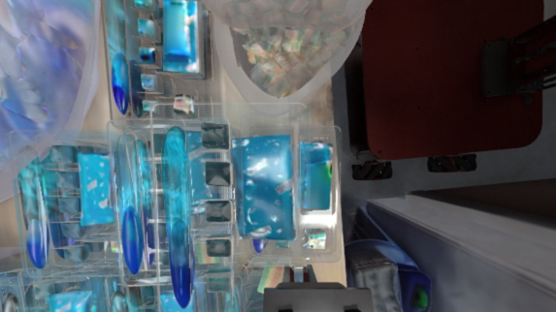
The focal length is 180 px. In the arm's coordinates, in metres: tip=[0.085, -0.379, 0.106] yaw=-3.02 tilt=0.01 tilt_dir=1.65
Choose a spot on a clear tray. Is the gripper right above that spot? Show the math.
Clear tray: at (86, 250)
Where the gripper would land: (294, 240)
Error right in the picture ≈ -0.222 m
Error up in the picture ≈ -0.006 m
Picture right, in the arm's axes = (cos(yaw), sin(yaw)) = (cos(-3.02), sin(-3.02)) = (-0.993, -0.121)
Picture up, in the arm's axes = (-sin(yaw), cos(yaw)) = (0.121, -0.993)
Move = error right × picture right + error up × picture up = -0.222 × (-0.993, -0.121) + (-0.006) × (0.121, -0.993) = (0.220, 0.033) m
New position = tip + move = (0.085, -0.379) + (0.220, 0.033) = (0.305, -0.346) m
Distance to move = √(0.220² + 0.033²) = 0.222 m
Lined up (within 0.02 m)? 0.222 ≥ 0.02, so no
